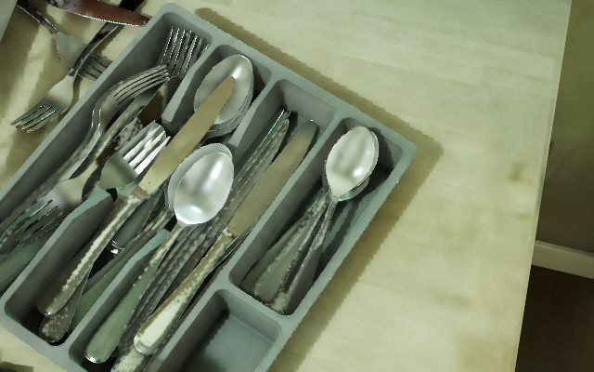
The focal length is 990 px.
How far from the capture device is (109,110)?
2.780 feet

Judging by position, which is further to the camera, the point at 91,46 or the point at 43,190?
the point at 91,46

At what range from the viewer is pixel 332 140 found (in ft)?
2.73

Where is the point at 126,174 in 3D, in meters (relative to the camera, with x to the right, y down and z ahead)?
(-0.142, -0.010, 0.830)

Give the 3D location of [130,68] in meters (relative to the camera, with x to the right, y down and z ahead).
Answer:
(-0.144, -0.102, 0.860)

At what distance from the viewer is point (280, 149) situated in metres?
0.86

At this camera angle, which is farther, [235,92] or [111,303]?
[235,92]

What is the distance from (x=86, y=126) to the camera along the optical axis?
2.767ft

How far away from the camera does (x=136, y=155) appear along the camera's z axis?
846 mm

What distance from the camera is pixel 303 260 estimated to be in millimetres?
806

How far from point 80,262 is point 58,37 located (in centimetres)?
22.3

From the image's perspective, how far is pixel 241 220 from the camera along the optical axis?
2.677 ft

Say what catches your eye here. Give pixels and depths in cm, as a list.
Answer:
- knife (166,164): 82.1 cm
- fork (58,173): 81.9 cm
- teaspoon (356,152): 81.0 cm
- spoon (210,179): 81.8 cm

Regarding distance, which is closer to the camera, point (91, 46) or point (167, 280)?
point (167, 280)

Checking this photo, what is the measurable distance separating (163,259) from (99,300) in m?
0.07

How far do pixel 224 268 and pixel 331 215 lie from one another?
9.9 centimetres

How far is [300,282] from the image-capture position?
79.6cm

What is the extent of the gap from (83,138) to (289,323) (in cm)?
24.8
